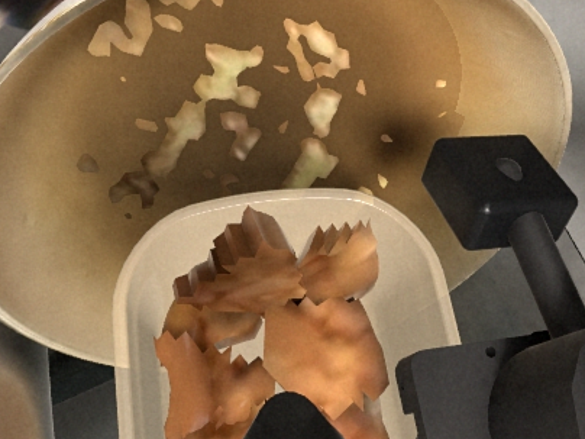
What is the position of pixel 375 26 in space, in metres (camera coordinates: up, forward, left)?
(0.098, 0.397, -0.042)

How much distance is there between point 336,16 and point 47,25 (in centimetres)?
16.1

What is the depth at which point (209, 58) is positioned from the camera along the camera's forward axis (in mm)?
387

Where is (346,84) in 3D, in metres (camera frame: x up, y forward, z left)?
(0.073, 0.424, -0.030)

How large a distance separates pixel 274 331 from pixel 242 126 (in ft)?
0.415

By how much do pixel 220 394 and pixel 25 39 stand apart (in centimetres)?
18.0

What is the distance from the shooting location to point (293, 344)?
0.358m

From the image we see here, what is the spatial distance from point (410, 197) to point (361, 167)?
0.036 m

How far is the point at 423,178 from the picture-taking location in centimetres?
29.7

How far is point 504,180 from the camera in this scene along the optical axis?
10.81 inches

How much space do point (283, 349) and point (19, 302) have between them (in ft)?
0.501

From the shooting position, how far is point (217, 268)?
0.335 metres

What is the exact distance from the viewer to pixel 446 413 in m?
0.251

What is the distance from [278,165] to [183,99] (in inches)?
3.20

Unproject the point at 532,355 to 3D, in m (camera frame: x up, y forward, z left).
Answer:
(-0.044, 0.250, -0.078)

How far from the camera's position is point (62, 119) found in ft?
1.295

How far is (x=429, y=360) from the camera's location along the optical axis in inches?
10.09

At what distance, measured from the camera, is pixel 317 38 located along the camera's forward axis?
39.2cm
